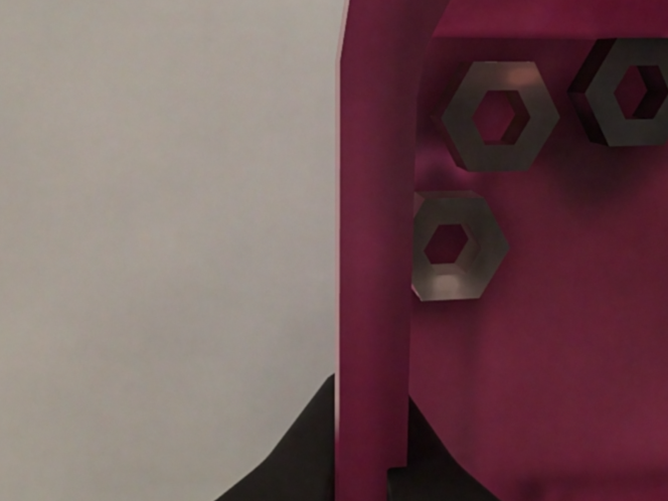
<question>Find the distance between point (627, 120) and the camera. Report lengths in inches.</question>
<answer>About 4.9 inches.</answer>
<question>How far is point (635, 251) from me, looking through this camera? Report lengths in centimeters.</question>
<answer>13.8 centimeters.</answer>
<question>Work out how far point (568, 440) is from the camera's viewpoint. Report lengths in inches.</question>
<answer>It's about 5.8 inches away.</answer>
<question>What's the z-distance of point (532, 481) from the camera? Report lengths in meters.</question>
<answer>0.147 meters.</answer>
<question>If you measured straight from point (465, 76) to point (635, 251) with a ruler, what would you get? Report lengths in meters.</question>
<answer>Just about 0.049 meters.</answer>
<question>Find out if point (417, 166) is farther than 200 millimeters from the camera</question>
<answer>No.</answer>
